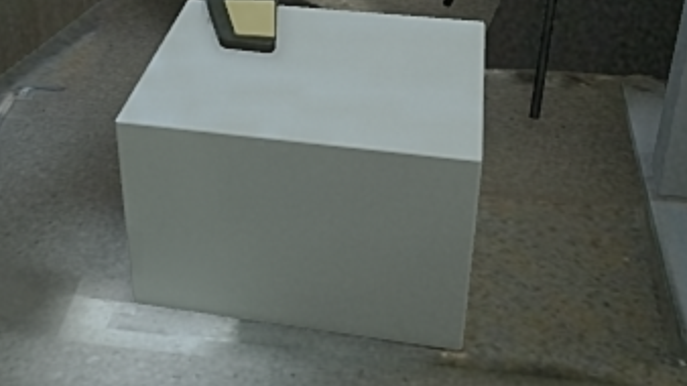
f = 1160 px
Hey, how wide's the white box at (340, 153)? Reply in plain English.
Answer: The white box at (340, 153) is approximately 0.46 metres in width.
Could you estimate how far the white box at (340, 153) is from the camera? Reply in plain English.
Answer: The white box at (340, 153) lies at roughly 1.42 metres from the camera.
